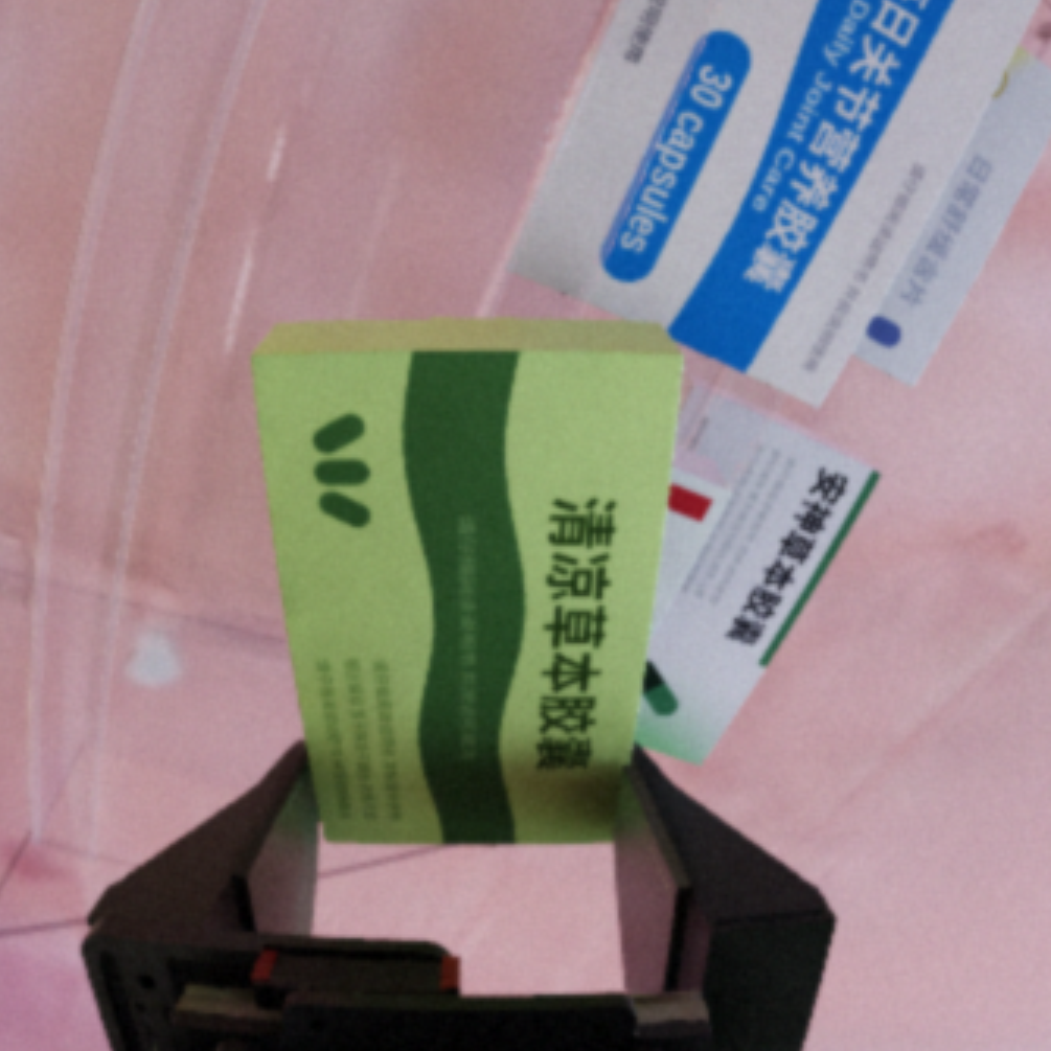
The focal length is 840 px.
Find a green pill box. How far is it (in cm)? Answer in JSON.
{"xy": [478, 701], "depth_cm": 17.1}
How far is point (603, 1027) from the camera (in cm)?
10.7
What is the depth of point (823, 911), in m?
0.12
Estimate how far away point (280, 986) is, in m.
0.11
